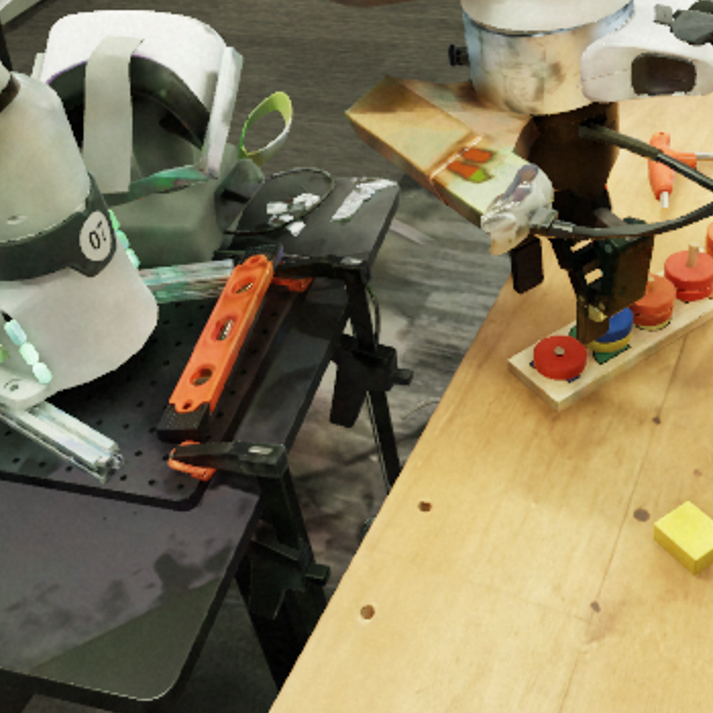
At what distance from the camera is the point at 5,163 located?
66.5 cm

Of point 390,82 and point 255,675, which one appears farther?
point 255,675

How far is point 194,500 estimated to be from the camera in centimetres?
73.7

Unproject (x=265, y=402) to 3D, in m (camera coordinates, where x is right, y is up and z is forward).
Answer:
(-0.076, -0.038, 0.811)

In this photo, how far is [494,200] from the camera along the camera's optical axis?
1.438ft

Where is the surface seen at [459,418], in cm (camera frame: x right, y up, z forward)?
(7.0, -4.2, 65.8)

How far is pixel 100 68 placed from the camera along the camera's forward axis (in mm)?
812

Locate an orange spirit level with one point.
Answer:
[190,420]

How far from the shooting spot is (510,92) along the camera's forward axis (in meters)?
0.481

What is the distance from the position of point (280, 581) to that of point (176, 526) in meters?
0.124

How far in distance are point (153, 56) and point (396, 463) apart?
1.606 feet

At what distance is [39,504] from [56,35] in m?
0.431

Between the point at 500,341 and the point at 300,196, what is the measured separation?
15.33 inches

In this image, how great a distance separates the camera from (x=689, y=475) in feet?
1.960

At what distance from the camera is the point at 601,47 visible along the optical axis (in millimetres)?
454

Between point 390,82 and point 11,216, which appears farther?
point 11,216

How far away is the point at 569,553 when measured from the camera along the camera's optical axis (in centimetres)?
57.1

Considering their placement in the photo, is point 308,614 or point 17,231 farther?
point 308,614

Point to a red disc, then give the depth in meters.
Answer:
[575,355], 0.654 meters
